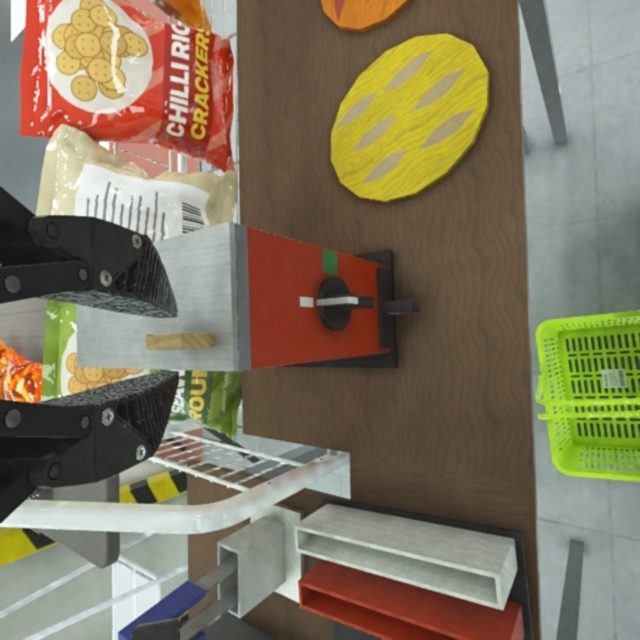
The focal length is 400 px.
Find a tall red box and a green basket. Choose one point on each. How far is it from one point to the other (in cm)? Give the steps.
Tall red box: at (223, 322), depth ≈ 20.6 cm
Green basket: at (567, 459), depth ≈ 94.4 cm
Offset across the image ≈ 70.7 cm
Depth offset = 94.4 - 20.6 = 73.8 cm
Total distance = sqrt(offset across the image^2 + depth offset^2) = sqrt(70.7^2 + 73.8^2) = 102.2 cm
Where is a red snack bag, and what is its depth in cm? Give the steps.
Location: (128, 68)
Edges: (120, 142), (143, 14)
Apparent span = sqrt((143 - 120)^2 + (142 - 14)^2) = 130 px
Physical span ≈ 13.9 cm
Distance = focal length * physical span / apparent span = 400 * 13.9 / 130 = 42.8 cm
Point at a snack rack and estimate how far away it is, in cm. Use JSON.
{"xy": [175, 520], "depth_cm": 28.2}
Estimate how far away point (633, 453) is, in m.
0.938
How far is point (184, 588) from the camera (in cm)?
34.1
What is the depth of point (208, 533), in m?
0.495
